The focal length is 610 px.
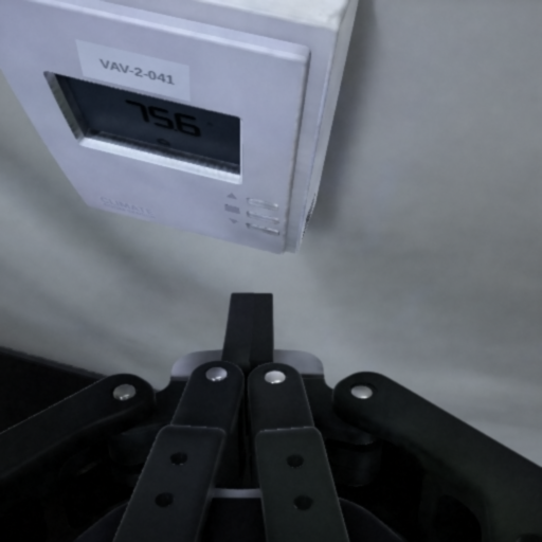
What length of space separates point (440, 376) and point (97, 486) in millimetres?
338

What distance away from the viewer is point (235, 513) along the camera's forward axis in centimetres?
10.0

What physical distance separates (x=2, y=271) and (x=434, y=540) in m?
0.462

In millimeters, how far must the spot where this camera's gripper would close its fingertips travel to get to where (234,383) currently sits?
50

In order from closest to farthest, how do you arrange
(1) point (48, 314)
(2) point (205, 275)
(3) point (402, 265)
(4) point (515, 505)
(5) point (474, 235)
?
(4) point (515, 505)
(5) point (474, 235)
(3) point (402, 265)
(2) point (205, 275)
(1) point (48, 314)

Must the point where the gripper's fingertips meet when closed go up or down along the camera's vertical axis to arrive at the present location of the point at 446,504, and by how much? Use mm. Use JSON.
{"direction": "down", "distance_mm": 28}

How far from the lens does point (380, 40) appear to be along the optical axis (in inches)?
5.59

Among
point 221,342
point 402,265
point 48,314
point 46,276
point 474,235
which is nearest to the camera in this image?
point 474,235

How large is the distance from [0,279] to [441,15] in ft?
1.625

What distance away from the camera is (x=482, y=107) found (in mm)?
154

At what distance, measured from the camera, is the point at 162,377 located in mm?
901

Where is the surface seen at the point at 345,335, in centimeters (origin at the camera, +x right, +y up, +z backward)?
(4.8, -4.1, -39.6)

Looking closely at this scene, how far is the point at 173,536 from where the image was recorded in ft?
0.291

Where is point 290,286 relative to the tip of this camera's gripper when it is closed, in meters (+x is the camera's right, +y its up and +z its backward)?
(0.016, 0.007, -0.155)

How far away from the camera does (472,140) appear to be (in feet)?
0.551

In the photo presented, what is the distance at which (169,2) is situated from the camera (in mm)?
120

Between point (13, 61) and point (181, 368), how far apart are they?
8.4 centimetres

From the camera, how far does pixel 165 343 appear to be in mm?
615

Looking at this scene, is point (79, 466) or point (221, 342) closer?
point (79, 466)

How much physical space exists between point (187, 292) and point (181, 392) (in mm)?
271

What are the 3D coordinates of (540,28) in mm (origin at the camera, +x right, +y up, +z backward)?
(56, 50, -126)

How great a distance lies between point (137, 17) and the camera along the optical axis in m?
0.125

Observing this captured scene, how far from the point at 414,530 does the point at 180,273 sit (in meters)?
0.264

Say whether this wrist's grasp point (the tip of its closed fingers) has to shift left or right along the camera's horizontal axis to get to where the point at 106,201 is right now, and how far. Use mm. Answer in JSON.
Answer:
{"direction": "left", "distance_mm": 52}

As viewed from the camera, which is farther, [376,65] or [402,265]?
[402,265]

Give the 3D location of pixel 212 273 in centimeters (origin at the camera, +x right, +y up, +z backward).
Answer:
(-3.4, -0.2, -35.0)

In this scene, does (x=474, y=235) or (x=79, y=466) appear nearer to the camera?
(x=79, y=466)
